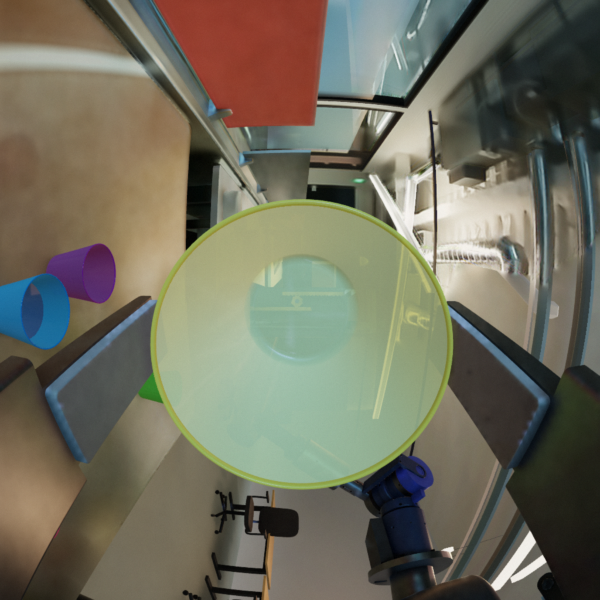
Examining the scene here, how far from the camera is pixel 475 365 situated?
6.2 cm

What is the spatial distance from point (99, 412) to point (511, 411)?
0.265 feet

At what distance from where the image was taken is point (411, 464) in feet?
1.985

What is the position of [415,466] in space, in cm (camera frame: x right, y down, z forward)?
(26.5, 38.0, 60.8)

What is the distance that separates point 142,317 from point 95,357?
22mm

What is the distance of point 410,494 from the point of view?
1.870 ft

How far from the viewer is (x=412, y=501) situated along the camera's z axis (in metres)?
0.554

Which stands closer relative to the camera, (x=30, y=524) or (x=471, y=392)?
(x=30, y=524)

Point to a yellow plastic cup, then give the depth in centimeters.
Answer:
(292, 392), 13.1 centimeters

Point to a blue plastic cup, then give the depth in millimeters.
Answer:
[24,320], 248 millimeters

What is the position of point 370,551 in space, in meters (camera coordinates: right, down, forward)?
(0.153, 0.544, 0.506)

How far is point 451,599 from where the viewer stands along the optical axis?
28.7 centimetres

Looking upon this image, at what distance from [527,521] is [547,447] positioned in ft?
0.053

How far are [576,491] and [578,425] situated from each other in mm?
11

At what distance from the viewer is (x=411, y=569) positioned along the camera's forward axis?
0.405m

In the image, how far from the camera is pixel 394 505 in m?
0.555

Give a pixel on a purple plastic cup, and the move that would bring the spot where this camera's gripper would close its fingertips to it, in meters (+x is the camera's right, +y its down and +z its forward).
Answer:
(96, 270), offset (-0.295, -0.051, 0.297)

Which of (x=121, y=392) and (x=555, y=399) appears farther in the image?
(x=121, y=392)

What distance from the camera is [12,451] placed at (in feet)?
0.093

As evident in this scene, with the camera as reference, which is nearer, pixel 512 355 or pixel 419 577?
pixel 512 355
